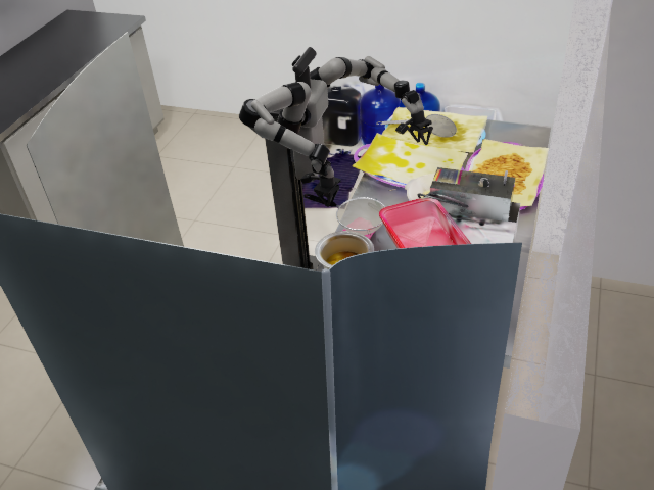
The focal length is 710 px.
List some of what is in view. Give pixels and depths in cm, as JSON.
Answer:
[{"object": "large silver mesh strainer", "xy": [367, 212], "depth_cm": 277.8}]

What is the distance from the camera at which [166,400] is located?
83.52 inches

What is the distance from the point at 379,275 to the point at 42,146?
3.759 ft

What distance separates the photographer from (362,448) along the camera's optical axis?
2.043m

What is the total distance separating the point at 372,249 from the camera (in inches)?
106.99

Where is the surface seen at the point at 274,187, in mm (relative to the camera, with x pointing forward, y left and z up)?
(3209, 239, 263)

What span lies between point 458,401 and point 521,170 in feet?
5.081

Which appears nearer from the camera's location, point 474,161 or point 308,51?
point 308,51

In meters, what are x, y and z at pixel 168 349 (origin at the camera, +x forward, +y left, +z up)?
(1.930, 0.435, -0.287)

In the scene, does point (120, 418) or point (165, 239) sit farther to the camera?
point (165, 239)

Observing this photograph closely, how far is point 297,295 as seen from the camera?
63.17 inches

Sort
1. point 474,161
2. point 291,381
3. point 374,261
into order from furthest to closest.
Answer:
point 474,161 > point 291,381 > point 374,261

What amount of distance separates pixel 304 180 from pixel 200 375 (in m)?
1.011

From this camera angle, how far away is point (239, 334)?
177.6 centimetres

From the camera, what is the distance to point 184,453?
2317 millimetres

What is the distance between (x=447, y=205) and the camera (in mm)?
2597

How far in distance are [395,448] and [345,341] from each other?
0.530 metres

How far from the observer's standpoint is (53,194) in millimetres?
2169
